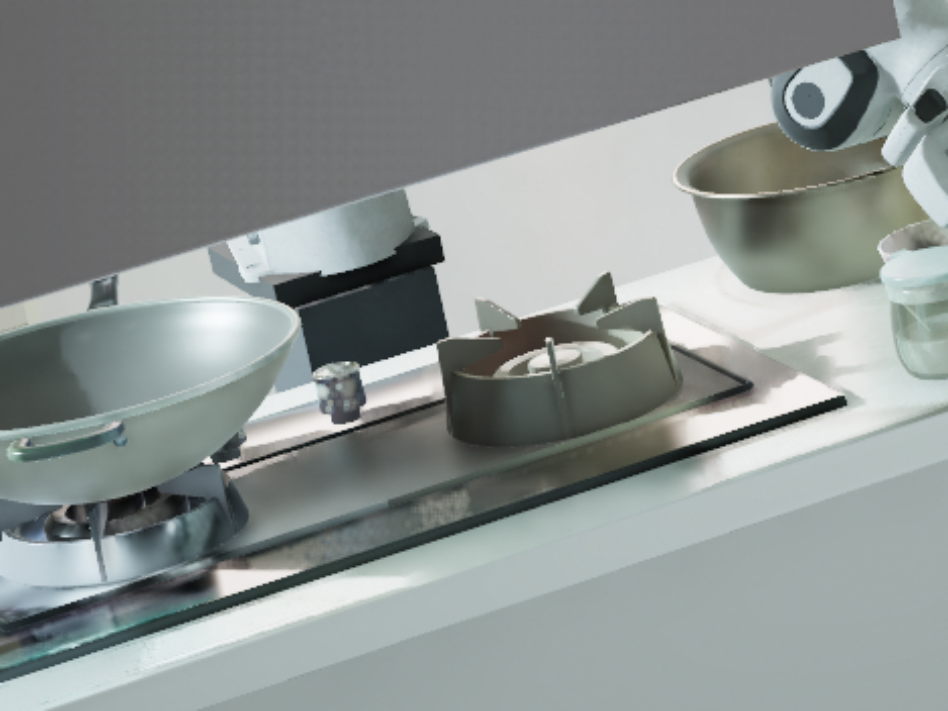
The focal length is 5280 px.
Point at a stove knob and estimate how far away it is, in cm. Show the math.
Location: (342, 390)
Edge pixels: (333, 363), (347, 423)
Size in pixels = √((347 - 333)² + (423 - 363)²) = 62 px
True size ≈ 5.3 cm
Depth = focal length · true size / size in pixels = 5280 · 5.3 / 62 = 451.4 cm
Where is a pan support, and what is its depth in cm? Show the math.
Location: (512, 423)
Edge pixels: (442, 385), (666, 339)
Size in pixels = √((666 - 442)² + (385 - 339)²) = 229 px
True size ≈ 19.1 cm
Depth = focal length · true size / size in pixels = 5280 · 19.1 / 229 = 440.4 cm
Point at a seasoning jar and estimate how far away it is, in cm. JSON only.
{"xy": [936, 279], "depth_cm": 432.1}
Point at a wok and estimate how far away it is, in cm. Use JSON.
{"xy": [136, 366], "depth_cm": 442.1}
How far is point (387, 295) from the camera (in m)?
4.988
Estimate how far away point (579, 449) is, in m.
4.330
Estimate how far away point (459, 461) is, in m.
4.351
